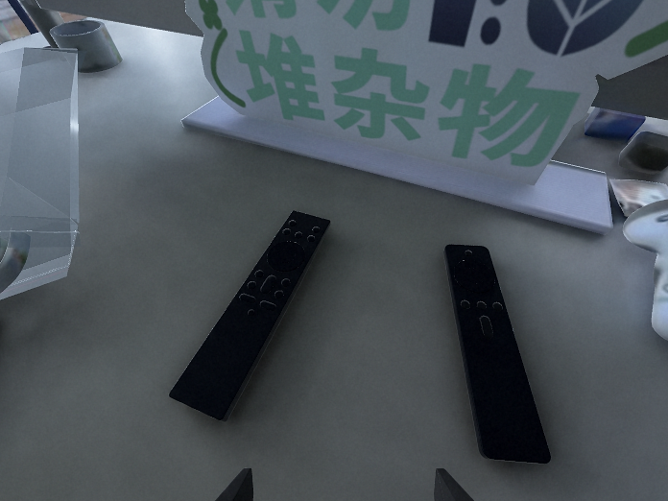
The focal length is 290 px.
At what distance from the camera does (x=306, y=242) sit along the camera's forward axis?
248 millimetres

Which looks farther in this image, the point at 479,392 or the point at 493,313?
the point at 493,313

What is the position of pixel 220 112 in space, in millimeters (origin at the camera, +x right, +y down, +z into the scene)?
(-153, -185, 402)

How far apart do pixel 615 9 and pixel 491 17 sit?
73 millimetres

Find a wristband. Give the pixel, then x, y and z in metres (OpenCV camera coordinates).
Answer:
(9, 267), at (-0.241, 0.013, 0.222)

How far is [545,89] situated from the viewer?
0.235 m

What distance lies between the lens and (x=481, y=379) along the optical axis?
0.179m

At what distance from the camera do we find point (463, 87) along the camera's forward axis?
0.260 m

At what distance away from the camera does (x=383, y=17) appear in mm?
246

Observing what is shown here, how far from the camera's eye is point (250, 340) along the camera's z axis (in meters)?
0.195

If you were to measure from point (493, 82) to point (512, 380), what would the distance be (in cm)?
23.4

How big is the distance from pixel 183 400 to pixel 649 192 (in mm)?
449

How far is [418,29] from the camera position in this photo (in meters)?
0.242

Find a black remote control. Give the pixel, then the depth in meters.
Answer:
[504, 408], 0.168 meters

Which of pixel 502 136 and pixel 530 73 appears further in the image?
pixel 502 136

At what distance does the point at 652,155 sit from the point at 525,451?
1.145 feet

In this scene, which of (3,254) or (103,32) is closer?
(3,254)

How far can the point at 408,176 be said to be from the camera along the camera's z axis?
314 millimetres

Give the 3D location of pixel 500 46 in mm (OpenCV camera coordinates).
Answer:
(129, -158, 228)
